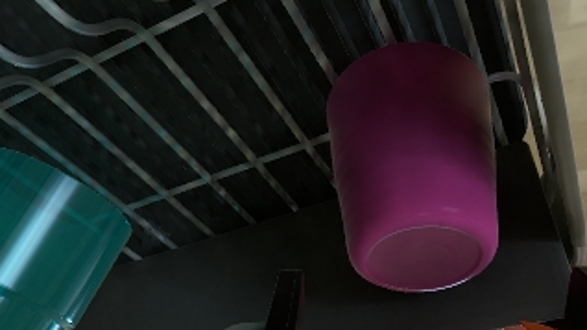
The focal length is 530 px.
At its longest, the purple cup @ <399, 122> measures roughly 10.3 cm.
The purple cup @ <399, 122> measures 6.4 cm across.
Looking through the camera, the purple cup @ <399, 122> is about 20.1 cm away.
